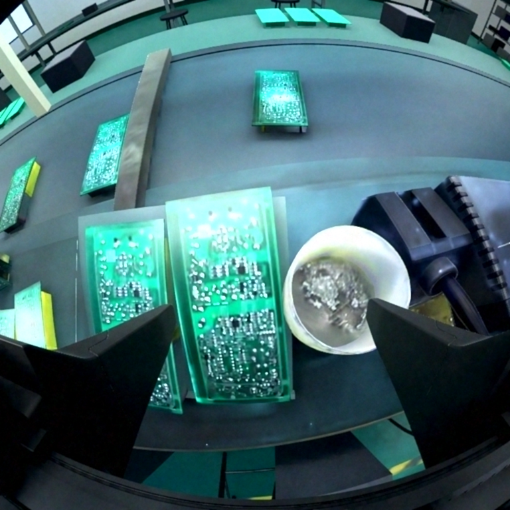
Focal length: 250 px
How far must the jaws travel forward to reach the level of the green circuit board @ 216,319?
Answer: approx. 73 mm
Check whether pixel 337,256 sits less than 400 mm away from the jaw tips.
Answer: yes
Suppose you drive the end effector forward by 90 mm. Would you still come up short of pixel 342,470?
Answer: no
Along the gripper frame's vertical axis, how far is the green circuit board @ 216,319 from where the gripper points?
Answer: down 48 mm
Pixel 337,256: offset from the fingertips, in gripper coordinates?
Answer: right 74 mm, down 19 mm, forward 146 mm
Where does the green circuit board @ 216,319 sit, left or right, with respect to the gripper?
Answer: left
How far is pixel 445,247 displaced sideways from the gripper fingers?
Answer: right 157 mm
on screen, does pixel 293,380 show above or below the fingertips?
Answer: below
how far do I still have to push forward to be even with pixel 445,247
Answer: approx. 82 mm
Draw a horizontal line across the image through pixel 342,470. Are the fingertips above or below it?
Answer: above
